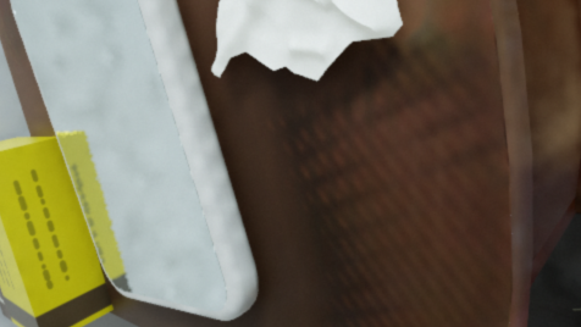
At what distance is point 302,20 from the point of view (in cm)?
16.8

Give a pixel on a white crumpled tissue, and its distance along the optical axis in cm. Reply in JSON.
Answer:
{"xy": [302, 1], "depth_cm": 16.4}

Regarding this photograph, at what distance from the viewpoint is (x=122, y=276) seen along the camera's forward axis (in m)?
0.318

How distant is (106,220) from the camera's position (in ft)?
1.010

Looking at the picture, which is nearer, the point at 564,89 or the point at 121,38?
the point at 121,38

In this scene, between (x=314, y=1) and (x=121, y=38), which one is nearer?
(x=314, y=1)

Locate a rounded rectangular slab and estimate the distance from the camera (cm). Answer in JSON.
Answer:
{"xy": [155, 149], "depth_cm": 24.0}

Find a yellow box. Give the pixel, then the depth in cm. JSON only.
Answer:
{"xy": [31, 220], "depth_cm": 35.1}

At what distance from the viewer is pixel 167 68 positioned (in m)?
0.215

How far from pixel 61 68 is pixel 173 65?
0.111 metres

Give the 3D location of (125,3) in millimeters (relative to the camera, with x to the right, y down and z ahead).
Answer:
(-77, -75, 220)

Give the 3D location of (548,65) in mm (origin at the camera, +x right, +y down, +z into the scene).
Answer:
(165, -63, 286)

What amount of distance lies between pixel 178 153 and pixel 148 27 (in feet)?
0.194

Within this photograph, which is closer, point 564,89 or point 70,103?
point 70,103

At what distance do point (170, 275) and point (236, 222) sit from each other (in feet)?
0.218

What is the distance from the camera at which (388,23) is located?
0.145 m

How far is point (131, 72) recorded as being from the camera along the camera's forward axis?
234mm

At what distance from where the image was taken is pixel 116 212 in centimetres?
29.5

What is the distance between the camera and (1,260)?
0.373 m

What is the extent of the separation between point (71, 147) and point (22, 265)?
10.5 cm
